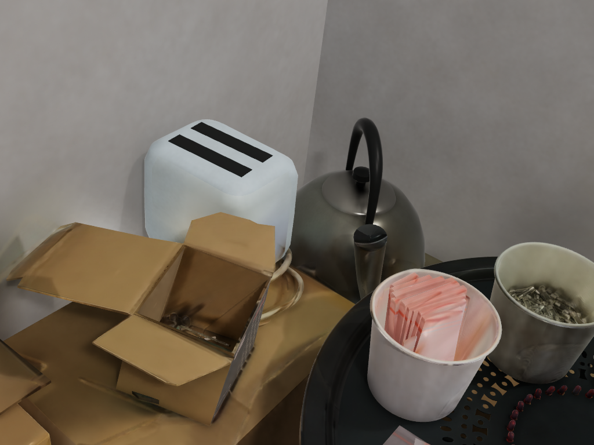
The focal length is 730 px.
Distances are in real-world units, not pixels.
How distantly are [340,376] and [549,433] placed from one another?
0.599 ft

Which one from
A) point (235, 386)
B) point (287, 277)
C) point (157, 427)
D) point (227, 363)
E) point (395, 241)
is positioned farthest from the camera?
point (395, 241)

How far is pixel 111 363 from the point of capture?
77.4 cm

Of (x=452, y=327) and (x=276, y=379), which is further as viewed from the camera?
(x=276, y=379)

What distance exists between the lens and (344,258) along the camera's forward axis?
3.171ft

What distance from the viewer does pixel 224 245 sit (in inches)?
29.65

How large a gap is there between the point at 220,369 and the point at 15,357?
0.20 metres

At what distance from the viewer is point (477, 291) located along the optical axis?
24.31 inches

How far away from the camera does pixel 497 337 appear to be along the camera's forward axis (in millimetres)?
577

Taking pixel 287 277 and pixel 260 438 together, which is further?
pixel 287 277

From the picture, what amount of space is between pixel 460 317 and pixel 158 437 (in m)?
0.32

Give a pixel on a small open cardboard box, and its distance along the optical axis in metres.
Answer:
(189, 379), 0.622 metres

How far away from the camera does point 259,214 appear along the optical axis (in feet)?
2.70

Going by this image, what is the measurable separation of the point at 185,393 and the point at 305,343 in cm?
16.8

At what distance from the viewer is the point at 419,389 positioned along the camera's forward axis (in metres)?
0.58

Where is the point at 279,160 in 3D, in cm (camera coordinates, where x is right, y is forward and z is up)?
(-2.0, 84.2, 7.1)

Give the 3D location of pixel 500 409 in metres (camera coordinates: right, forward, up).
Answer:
(0.177, 0.633, -0.163)

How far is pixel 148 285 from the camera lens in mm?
702

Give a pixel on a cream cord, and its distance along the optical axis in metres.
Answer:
(268, 314), 0.848 metres
